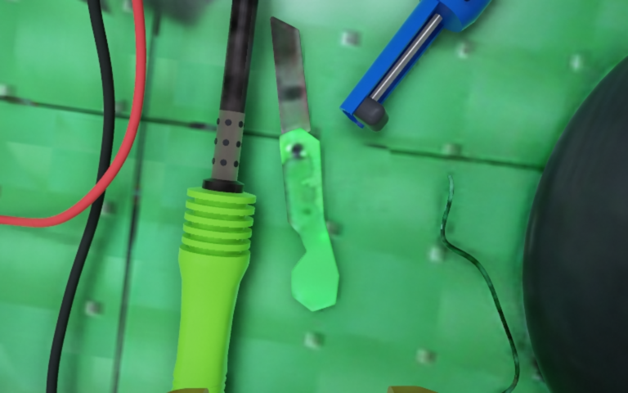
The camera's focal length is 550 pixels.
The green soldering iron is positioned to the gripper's left.
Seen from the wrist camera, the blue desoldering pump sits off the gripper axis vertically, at 0.030m up.
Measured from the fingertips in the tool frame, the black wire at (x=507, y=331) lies 0.083m right, 0.066m down and 0.102m forward.
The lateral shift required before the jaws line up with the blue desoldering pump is 0.031m right.
